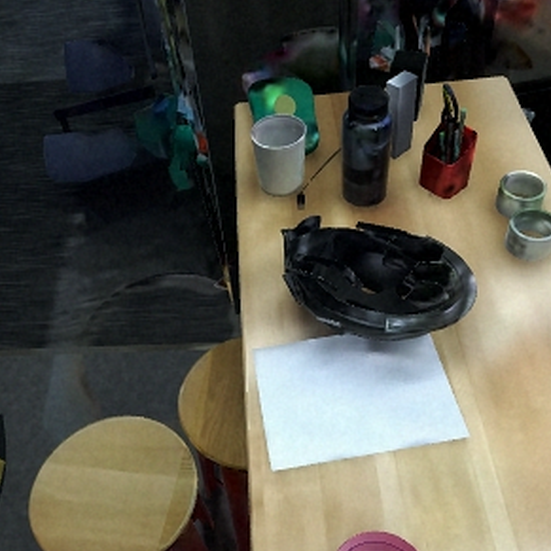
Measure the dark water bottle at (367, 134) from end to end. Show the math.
Physical span ≈ 21.9 cm
Endpoints: (367, 85), (367, 207)
Apparent span = 207 - 85 = 122 px
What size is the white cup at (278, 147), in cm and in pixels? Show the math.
Physical span ≈ 15.3 cm
Endpoints: (278, 113), (278, 196)
Apparent span = 196 - 113 = 83 px
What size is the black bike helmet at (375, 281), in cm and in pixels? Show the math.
Physical span ≈ 27.7 cm
Endpoints: (284, 267), (475, 298)
Apparent span = √((475 - 284)² + (298 - 267)²) = 193 px
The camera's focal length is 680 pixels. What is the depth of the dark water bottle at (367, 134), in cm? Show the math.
Depth = focal length · physical span / apparent span = 680 · 21.9 / 122 = 122.1 cm
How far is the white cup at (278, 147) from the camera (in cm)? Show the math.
Depth = focal length · physical span / apparent span = 680 · 15.3 / 83 = 125.3 cm
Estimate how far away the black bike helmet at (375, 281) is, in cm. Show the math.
Depth = focal length · physical span / apparent span = 680 · 27.7 / 193 = 97.6 cm
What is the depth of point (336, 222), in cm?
124.8
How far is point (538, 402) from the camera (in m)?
0.981
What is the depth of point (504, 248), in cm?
117.1
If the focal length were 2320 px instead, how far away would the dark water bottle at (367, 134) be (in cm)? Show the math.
Depth = focal length · physical span / apparent span = 2320 · 21.9 / 122 = 416.5 cm
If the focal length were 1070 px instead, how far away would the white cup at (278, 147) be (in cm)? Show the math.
Depth = focal length · physical span / apparent span = 1070 · 15.3 / 83 = 197.2 cm
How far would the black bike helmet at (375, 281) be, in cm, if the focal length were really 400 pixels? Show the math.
Depth = focal length · physical span / apparent span = 400 · 27.7 / 193 = 57.4 cm
